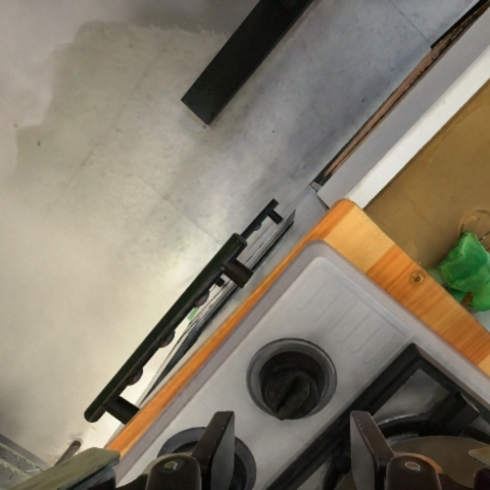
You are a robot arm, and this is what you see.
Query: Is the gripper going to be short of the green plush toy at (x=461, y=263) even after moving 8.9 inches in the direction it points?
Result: Nope.
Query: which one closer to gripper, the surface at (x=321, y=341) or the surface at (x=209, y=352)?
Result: the surface at (x=321, y=341)
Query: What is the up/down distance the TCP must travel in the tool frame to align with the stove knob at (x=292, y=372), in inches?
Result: Estimate: 0.5 inches up.
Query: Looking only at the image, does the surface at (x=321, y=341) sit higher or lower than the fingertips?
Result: In the image, the surface at (x=321, y=341) appears higher than the fingertips.
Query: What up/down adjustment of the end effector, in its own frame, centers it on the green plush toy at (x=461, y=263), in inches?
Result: You need 2.8 inches up.
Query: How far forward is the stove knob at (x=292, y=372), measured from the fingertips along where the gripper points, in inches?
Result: Something like 1.7 inches.
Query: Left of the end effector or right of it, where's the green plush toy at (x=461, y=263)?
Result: Right!
